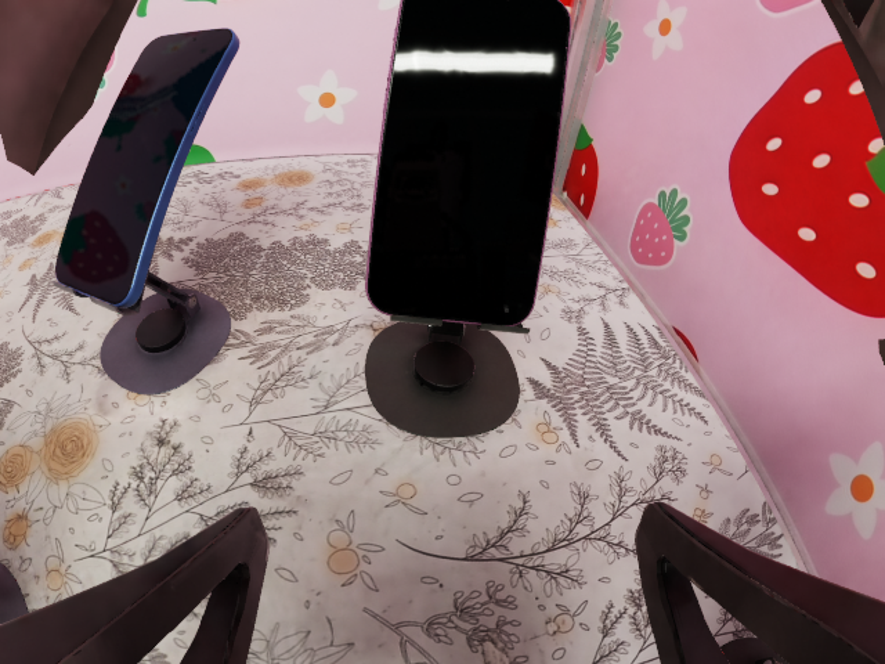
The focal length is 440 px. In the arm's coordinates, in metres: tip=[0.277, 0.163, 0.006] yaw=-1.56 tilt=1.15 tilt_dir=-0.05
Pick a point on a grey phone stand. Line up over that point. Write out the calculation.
Grey phone stand: at (138, 361)
Going straight down, the gripper lands at: (422, 602)
Offset right in the image: about -0.168 m
Offset up in the image: about 0.104 m
Image right, in the arm's axes = (cos(yaw), sin(yaw)) = (cos(-1.56), sin(-1.56)) = (0.011, -1.000)
Image up, in the arm's axes = (-sin(yaw), cos(yaw)) = (1.000, 0.011)
Move = offset right * image right + offset up * image up = -0.168 * (0.011, -1.000) + 0.104 * (1.000, 0.011) = (0.102, 0.169) m
New position = tip + move = (0.277, 0.163) + (0.102, 0.169) = (0.379, 0.332) m
Distance to move = sqrt(0.102^2 + 0.169^2) = 0.197 m
Lined up before the move (within 0.02 m)? 0.197 >= 0.02, so no
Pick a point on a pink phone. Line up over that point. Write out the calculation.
Pink phone: at (498, 170)
Going straight down, the gripper lands at: (422, 602)
Offset right in the image: about 0.015 m
Offset up in the image: about 0.129 m
Image right, in the arm's axes = (cos(yaw), sin(yaw)) = (cos(-1.56), sin(-1.56)) = (0.011, -1.000)
Image up, in the arm's axes = (-sin(yaw), cos(yaw)) = (1.000, 0.011)
Move = offset right * image right + offset up * image up = 0.015 * (0.011, -1.000) + 0.129 * (1.000, 0.011) = (0.129, -0.014) m
New position = tip + move = (0.277, 0.163) + (0.129, -0.014) = (0.406, 0.149) m
Distance to move = sqrt(0.129^2 + (-0.014)^2) = 0.130 m
Lined up before the move (within 0.02 m)? 0.130 >= 0.02, so no
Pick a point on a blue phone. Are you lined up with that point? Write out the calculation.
Blue phone: at (109, 241)
Going straight down, the gripper lands at: (422, 602)
Offset right in the image: about -0.158 m
Offset up in the image: about 0.111 m
Image right, in the arm's axes = (cos(yaw), sin(yaw)) = (cos(-1.56), sin(-1.56)) = (0.011, -1.000)
Image up, in the arm's axes = (-sin(yaw), cos(yaw)) = (1.000, 0.011)
Move = offset right * image right + offset up * image up = -0.158 * (0.011, -1.000) + 0.111 * (1.000, 0.011) = (0.109, 0.159) m
New position = tip + move = (0.277, 0.163) + (0.109, 0.159) = (0.386, 0.322) m
Distance to move = sqrt(0.109^2 + 0.159^2) = 0.193 m
Lined up (within 0.02 m)? 0.193 >= 0.02, so no
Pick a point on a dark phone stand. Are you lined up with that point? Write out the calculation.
Dark phone stand: at (433, 379)
Going straight down, the gripper lands at: (422, 602)
Offset right in the image: about 0.002 m
Offset up in the image: about 0.109 m
Image right, in the arm's axes = (cos(yaw), sin(yaw)) = (cos(-1.56), sin(-1.56)) = (0.011, -1.000)
Image up, in the arm's axes = (-sin(yaw), cos(yaw)) = (1.000, 0.011)
Move = offset right * image right + offset up * image up = 0.002 * (0.011, -1.000) + 0.109 * (1.000, 0.011) = (0.109, -0.001) m
New position = tip + move = (0.277, 0.163) + (0.109, -0.001) = (0.386, 0.162) m
Distance to move = sqrt(0.109^2 + (-0.001)^2) = 0.109 m
Lined up (within 0.02 m)? 0.109 >= 0.02, so no
